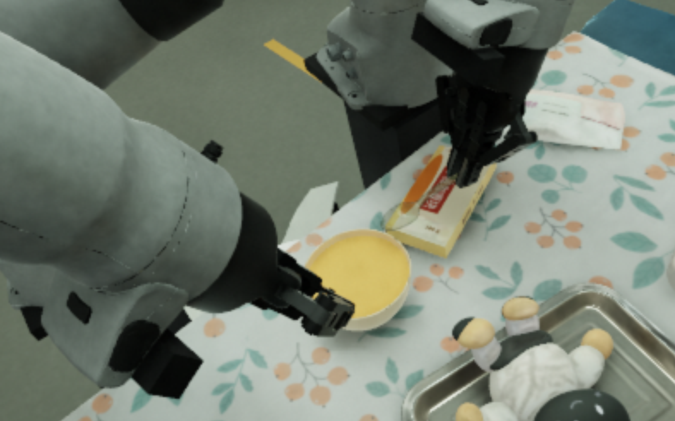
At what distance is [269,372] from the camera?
714 mm

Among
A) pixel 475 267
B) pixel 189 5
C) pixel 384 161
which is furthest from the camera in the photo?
pixel 384 161

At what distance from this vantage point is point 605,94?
2.931 ft

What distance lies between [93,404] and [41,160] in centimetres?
53.4

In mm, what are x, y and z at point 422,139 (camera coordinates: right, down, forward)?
(122, -101, 973)

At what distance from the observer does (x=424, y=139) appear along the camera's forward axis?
38.41 inches

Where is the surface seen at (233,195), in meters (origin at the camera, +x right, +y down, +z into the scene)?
(-0.055, -0.008, 0.370)

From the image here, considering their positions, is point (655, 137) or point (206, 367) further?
point (655, 137)

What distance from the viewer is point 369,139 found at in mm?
1037

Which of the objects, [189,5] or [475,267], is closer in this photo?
[189,5]

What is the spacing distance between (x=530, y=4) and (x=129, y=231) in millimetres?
397

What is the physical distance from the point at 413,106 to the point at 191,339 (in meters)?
0.43

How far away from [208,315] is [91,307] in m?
0.42

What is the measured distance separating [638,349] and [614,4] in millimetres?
602

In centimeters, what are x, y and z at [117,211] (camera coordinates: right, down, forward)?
(-9.6, 0.0, 30.2)

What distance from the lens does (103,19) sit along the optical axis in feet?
1.03

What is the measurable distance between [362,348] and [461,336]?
140 mm

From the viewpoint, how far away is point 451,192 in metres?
0.80

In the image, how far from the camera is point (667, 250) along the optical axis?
717mm

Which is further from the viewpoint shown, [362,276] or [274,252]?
[362,276]

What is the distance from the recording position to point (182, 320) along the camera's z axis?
2.974 feet

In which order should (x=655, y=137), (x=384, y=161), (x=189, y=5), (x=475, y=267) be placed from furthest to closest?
1. (x=384, y=161)
2. (x=655, y=137)
3. (x=475, y=267)
4. (x=189, y=5)

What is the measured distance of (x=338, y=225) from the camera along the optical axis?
0.83 metres
